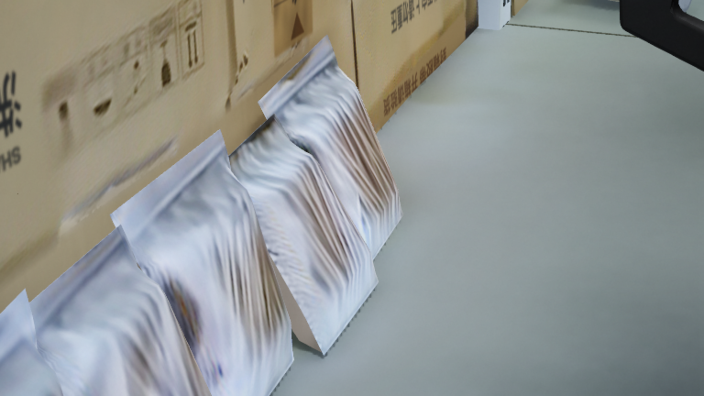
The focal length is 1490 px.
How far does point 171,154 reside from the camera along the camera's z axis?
0.581 meters

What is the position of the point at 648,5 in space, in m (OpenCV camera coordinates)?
(0.073, -0.047, 0.367)

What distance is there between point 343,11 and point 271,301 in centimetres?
23.6

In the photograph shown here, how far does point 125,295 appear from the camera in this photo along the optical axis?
48.8cm

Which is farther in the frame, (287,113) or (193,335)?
(287,113)

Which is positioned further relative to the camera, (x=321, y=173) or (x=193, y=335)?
(x=321, y=173)

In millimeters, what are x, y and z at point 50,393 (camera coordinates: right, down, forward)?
(-88, 57, 436)

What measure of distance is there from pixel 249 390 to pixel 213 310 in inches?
1.34

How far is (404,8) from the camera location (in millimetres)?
860

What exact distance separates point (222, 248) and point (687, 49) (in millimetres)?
228

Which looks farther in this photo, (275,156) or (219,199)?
(275,156)

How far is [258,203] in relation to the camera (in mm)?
591

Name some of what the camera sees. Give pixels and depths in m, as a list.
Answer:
- white slotted shelf post (487,20): 1.015 m

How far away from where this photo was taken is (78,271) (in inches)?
18.84

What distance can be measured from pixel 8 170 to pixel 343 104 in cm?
23.4

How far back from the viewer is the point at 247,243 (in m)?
0.561

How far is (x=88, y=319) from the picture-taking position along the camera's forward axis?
0.471 m

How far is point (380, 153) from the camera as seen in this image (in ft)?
2.299
